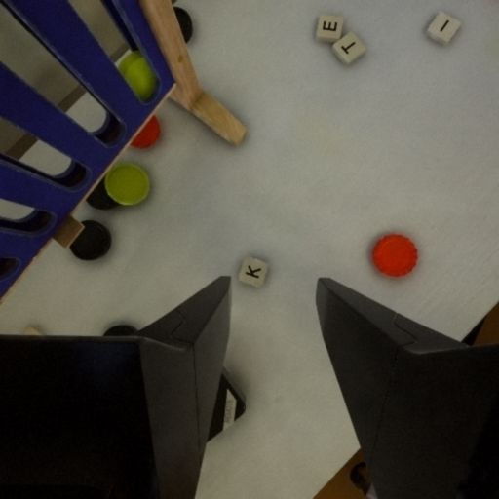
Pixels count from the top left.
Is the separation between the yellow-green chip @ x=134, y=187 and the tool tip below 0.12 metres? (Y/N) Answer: N
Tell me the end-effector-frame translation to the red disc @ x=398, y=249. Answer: 0.102 metres right, 0.027 metres down, 0.112 metres forward
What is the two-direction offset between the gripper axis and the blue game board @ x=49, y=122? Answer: 0.103 metres left, 0.059 metres up
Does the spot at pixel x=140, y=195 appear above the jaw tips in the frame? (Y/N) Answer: Y
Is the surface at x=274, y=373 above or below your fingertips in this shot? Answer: below
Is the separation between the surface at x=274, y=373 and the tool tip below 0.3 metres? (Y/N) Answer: Y
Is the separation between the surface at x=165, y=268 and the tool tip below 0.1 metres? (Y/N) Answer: N
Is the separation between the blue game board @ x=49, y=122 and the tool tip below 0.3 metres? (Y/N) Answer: Y
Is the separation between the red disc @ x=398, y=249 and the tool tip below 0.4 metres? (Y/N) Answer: Y
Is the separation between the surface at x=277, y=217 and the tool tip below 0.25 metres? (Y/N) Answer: Y
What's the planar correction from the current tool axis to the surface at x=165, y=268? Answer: 0.076 metres left, 0.047 metres down
